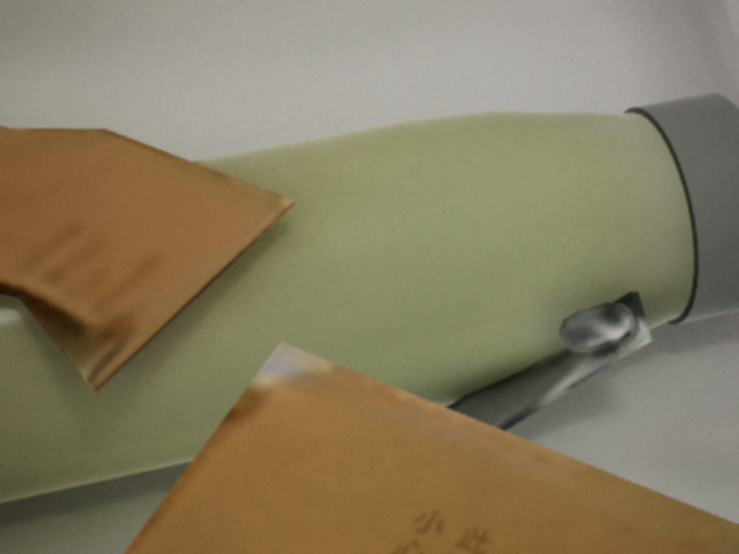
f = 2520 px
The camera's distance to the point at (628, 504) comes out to 10.0 in.
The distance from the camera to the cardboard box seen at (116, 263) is 19.4 in.
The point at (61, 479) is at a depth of 20.2 in.
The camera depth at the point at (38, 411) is 19.5 in.
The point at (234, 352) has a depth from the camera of 19.9 in.
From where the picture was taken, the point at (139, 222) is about 19.7 in away.
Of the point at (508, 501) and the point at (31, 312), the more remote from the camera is the point at (31, 312).
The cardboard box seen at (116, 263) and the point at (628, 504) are 9.9 in apart.
